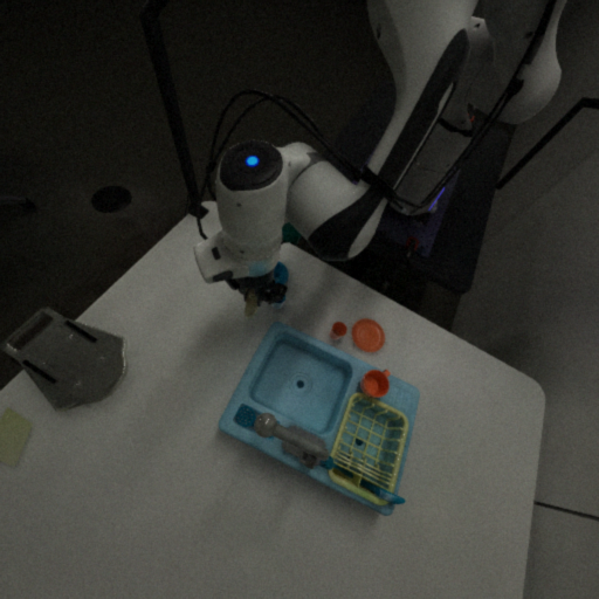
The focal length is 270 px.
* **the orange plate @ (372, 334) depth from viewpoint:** 793mm
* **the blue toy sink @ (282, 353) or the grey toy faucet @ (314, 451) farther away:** the blue toy sink
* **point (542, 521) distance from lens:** 632mm
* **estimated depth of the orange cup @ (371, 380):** 632mm
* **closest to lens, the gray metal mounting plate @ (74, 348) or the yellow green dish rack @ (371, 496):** the yellow green dish rack
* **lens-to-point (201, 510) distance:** 573mm
